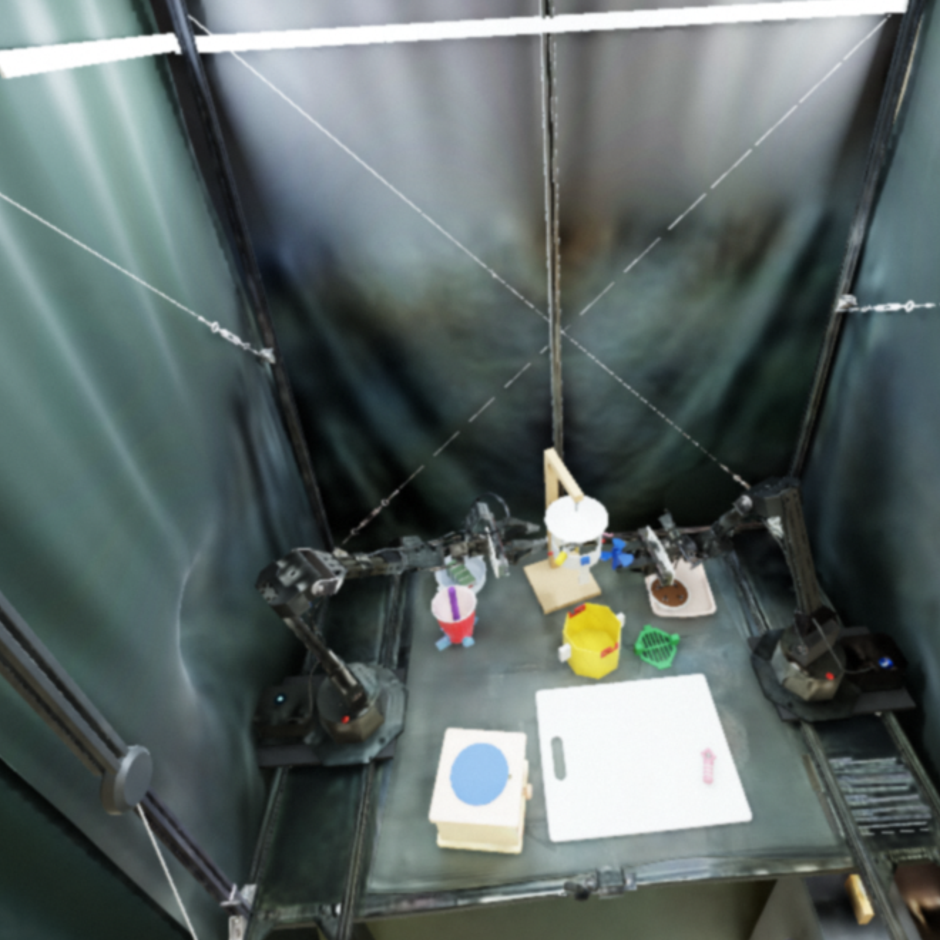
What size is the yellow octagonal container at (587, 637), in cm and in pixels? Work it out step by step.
Actual size ≈ 12.1 cm
Endpoints: (562, 634), (619, 646)
Size in the image = √((619 − 562)² + (646 − 634)²) = 58 px
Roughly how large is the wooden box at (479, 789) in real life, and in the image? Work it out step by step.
Actual size ≈ 17.1 cm
Endpoints: (434, 785), (530, 794)
Size in the image = √((530 − 434)² + (794 − 785)²) = 96 px
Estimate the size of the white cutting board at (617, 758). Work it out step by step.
Actual size ≈ 36.1 cm
Endpoints: (542, 766), (728, 747)
Size in the image = √((728 − 542)² + (766 − 747)²) = 187 px
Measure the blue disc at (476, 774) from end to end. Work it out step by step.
Actual size ≈ 10.1 cm
Endpoints: (450, 774), (508, 774)
Size in the image = 508 − 450 = 58 px
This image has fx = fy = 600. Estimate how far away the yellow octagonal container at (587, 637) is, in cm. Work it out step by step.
Distance from the camera = focal length × actual size ÷ size in the image = 600 × 12.1 ÷ 58 = 125.2 cm
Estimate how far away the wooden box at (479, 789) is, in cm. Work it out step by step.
Distance from the camera = focal length × actual size ÷ size in the image = 600 × 17.1 ÷ 96 = 106.9 cm
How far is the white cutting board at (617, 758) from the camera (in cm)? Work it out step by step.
Distance from the camera = focal length × actual size ÷ size in the image = 600 × 36.1 ÷ 187 = 115.8 cm
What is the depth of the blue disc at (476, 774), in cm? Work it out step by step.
Distance from the camera = focal length × actual size ÷ size in the image = 600 × 10.1 ÷ 58 = 104.5 cm
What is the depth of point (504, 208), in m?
1.128
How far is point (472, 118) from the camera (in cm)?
104.7
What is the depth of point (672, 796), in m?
1.093
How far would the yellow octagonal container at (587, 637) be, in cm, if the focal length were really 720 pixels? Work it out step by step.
Distance from the camera = focal length × actual size ÷ size in the image = 720 × 12.1 ÷ 58 = 150.2 cm
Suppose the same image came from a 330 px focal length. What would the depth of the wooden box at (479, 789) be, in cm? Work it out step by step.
Distance from the camera = focal length × actual size ÷ size in the image = 330 × 17.1 ÷ 96 = 58.8 cm
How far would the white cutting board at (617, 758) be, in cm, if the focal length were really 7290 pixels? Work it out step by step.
Distance from the camera = focal length × actual size ÷ size in the image = 7290 × 36.1 ÷ 187 = 1407.3 cm
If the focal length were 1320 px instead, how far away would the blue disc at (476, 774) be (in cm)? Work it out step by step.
Distance from the camera = focal length × actual size ÷ size in the image = 1320 × 10.1 ÷ 58 = 229.9 cm
